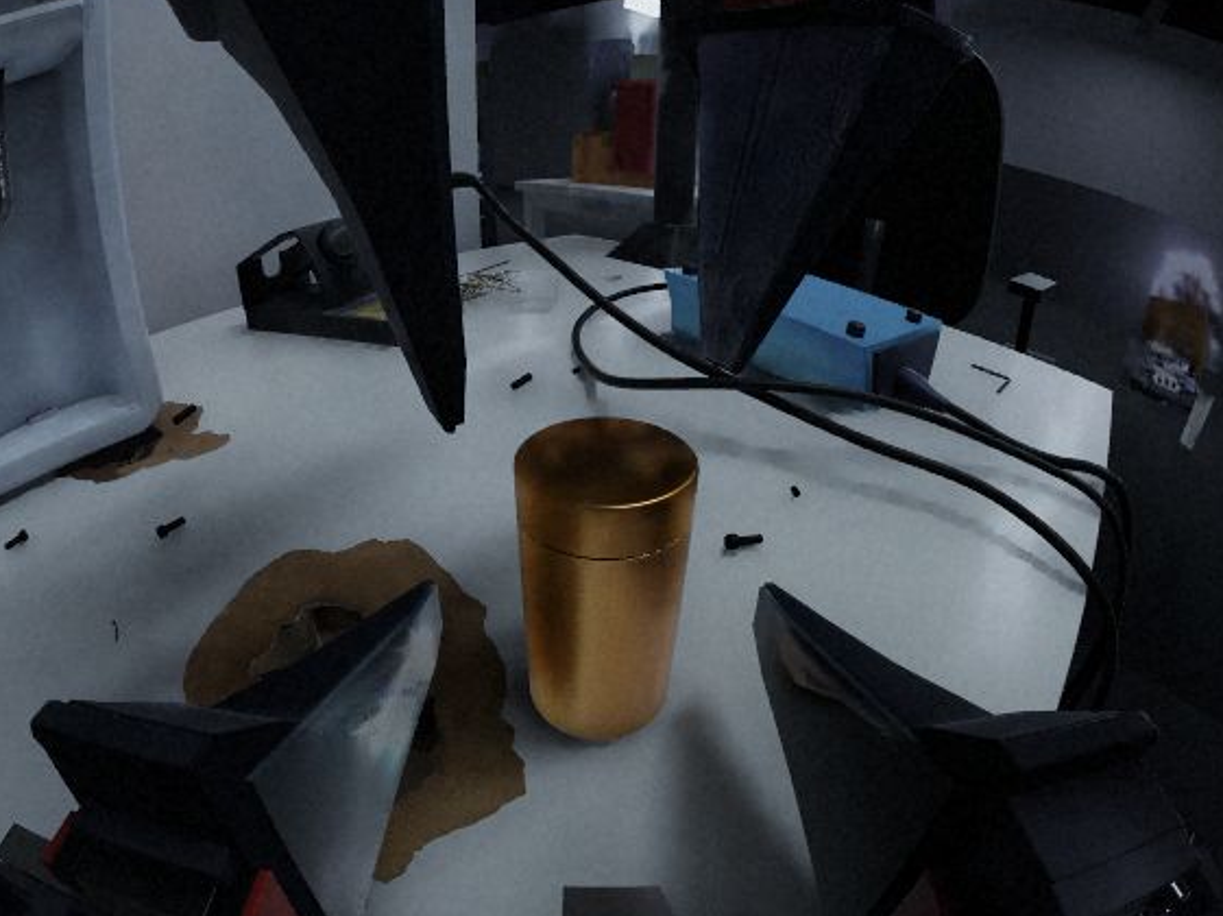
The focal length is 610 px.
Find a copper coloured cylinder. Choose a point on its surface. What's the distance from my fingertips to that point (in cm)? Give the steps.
Where the fingertips would meet: pixel (599, 600), depth ≈ 12.9 cm
Copper coloured cylinder: pixel (607, 609), depth ≈ 10.7 cm
Forward = object depth - fingertip depth = 10.7 - 12.9 = -2.2 cm
Right of the fingertips ≈ 0.1 cm
Down from the fingertips ≈ -0.2 cm
Total distance = sqrt(forward^2 + right^2 + down^2) = sqrt((-2.2)^2 + 0.1^2 + (-0.2)^2) = 2.2 cm
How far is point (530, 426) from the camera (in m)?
0.260
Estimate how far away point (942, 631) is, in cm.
15.6
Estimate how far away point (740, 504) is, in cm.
21.1
